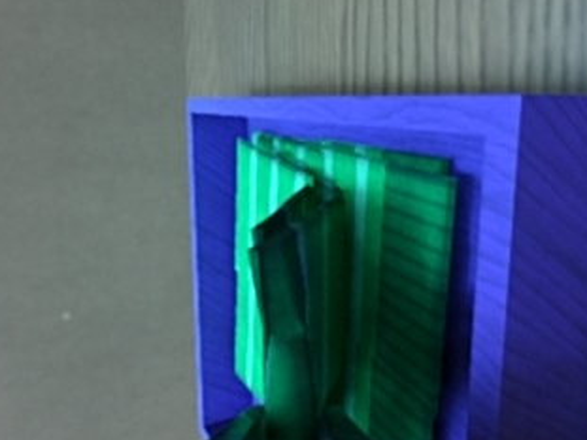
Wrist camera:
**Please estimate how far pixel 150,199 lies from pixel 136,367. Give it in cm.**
15.1 centimetres

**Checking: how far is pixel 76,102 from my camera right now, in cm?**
40.0 centimetres

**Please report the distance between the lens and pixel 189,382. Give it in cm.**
48.8 centimetres

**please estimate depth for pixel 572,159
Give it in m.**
0.101 metres

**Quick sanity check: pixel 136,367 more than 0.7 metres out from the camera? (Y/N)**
N

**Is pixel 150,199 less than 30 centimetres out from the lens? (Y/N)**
N

